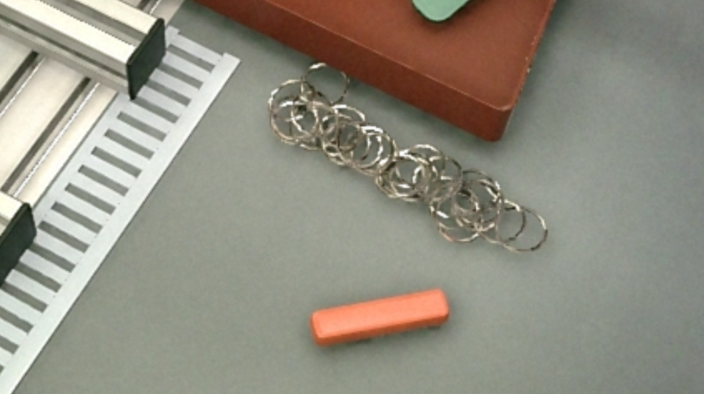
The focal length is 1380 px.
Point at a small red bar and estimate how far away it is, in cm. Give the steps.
Location: (355, 328)
Opposite edges: (311, 330), (447, 305)
Span in pixels = √((447 - 311)² + (330 - 305)²) = 138 px
True span ≈ 5.9 cm
Depth = focal length × true span / span in pixels = 1380 × 5.9 / 138 = 59.0 cm
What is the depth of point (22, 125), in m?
0.642
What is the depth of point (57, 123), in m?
0.652
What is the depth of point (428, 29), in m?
0.654
